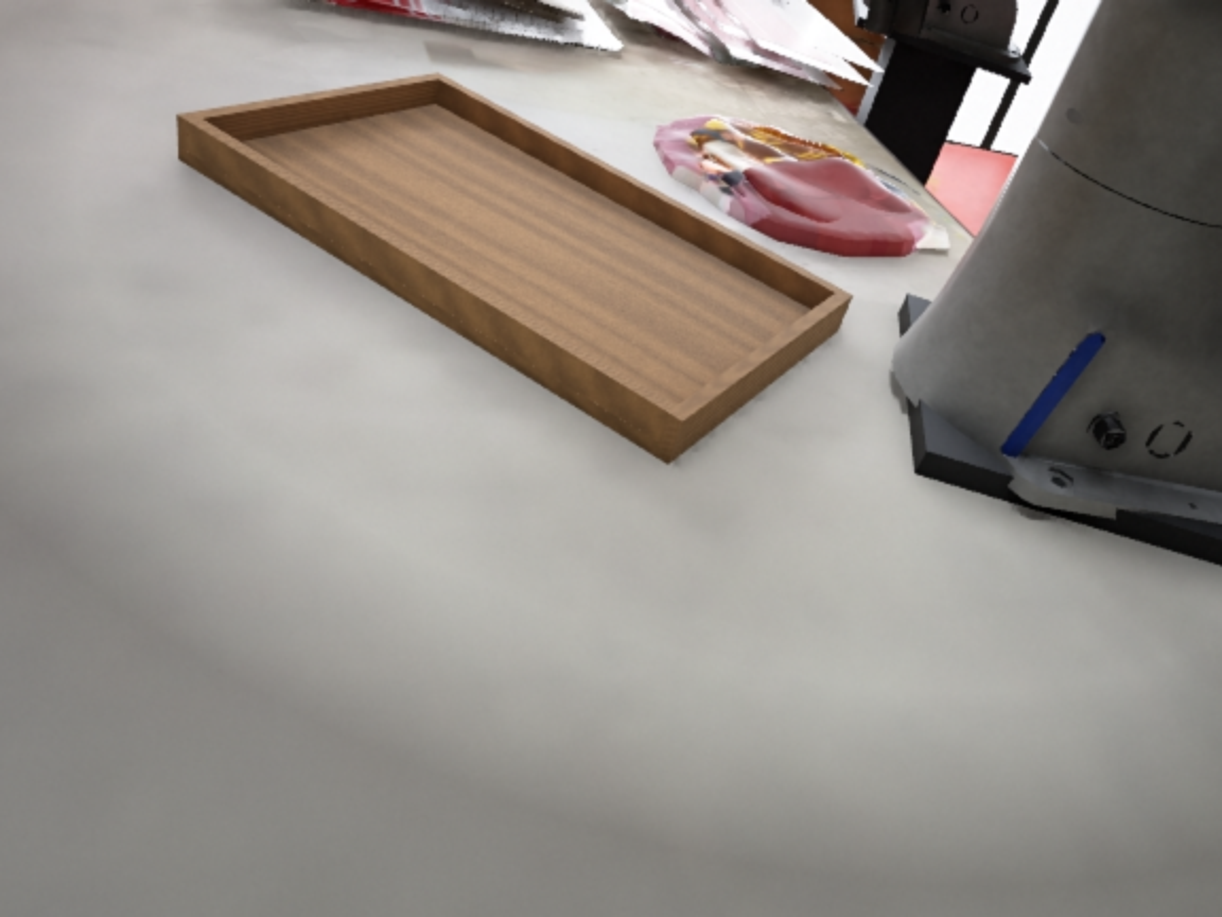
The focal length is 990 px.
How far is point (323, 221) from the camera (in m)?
0.488
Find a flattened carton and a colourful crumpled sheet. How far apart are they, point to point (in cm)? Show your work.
Flattened carton: at (764, 20), depth ≈ 100.3 cm
Colourful crumpled sheet: at (722, 153), depth ≈ 72.1 cm
Difference across the image ≈ 22.7 cm
Depth difference = 100.3 - 72.1 = 28.2 cm
Total distance = √(difference across the image² + depth difference²) = √(22.7² + 28.2²) = 36.2 cm
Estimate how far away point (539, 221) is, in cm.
56.9
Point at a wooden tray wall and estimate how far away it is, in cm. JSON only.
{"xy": [586, 172], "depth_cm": 62.0}
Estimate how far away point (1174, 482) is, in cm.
51.6
